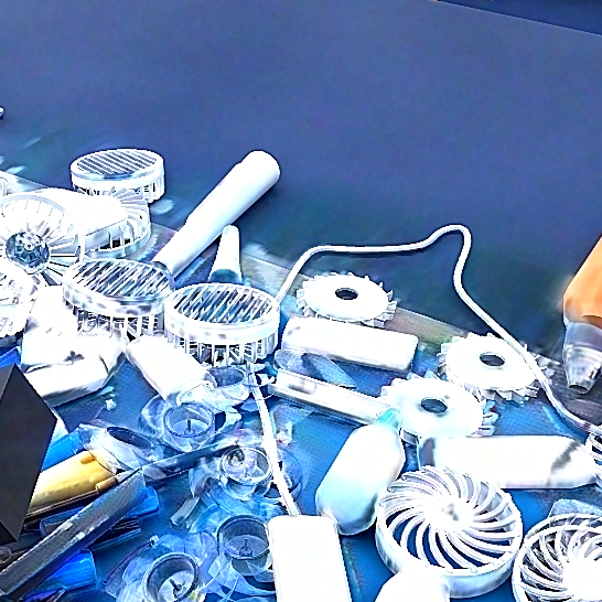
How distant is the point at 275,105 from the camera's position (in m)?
0.839

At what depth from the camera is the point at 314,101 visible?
0.846 meters

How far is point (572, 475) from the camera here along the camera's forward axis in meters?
0.500

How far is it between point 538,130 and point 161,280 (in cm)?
36.6

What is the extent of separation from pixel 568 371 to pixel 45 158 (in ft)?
1.335

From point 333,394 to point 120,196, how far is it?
0.703ft

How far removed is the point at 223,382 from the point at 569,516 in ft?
0.590

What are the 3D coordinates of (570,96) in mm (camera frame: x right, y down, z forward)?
(220, -167, 866)

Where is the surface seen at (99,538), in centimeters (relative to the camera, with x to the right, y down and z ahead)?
(-8.8, 10.4, 46.2)

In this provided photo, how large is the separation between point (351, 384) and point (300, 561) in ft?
0.449

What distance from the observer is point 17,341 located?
1.819 ft

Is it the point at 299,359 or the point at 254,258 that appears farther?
the point at 254,258

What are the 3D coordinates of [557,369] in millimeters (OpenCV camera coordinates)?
(139, 37, 578)

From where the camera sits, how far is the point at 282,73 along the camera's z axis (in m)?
0.890

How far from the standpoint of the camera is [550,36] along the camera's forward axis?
0.970m

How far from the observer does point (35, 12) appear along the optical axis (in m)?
0.990

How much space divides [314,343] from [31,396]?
0.306 meters

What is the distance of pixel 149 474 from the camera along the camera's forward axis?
0.480 metres

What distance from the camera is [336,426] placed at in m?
0.534
